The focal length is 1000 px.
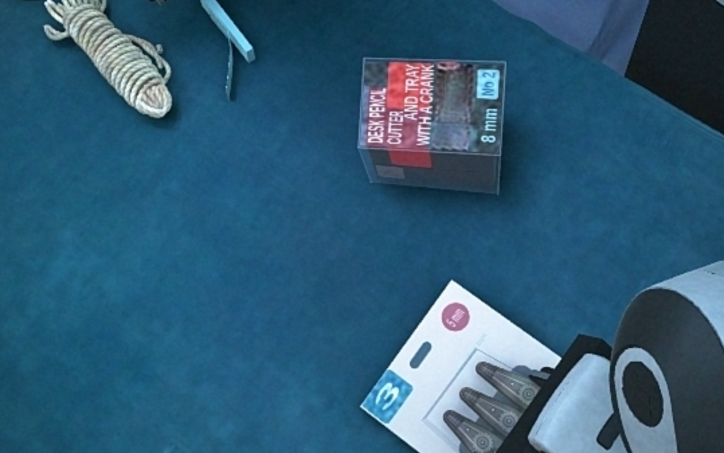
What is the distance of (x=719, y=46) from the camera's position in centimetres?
95.0

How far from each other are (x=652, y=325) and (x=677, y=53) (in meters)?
0.601

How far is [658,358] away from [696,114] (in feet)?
2.184

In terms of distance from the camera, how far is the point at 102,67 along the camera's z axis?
2.942 ft

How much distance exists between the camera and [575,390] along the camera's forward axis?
1.843 feet

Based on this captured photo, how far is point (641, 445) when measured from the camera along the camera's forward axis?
1.625ft

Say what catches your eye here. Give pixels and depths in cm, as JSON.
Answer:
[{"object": "clear plastic box", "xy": [446, 127], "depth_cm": 79.4}]

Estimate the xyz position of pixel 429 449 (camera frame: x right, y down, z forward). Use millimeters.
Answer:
(52, 172, 770)

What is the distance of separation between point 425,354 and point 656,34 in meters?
0.440

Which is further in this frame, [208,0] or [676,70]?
[676,70]

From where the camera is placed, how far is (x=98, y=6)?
0.937 metres

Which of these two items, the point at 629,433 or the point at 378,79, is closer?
the point at 629,433

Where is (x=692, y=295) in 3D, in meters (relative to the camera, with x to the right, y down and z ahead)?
(0.156, 0.032, 0.472)

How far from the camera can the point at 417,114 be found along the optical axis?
800mm

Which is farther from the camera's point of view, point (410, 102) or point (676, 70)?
point (676, 70)

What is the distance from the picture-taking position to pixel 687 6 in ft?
3.077

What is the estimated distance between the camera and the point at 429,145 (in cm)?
79.0

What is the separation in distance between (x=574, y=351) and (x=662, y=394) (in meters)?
0.138
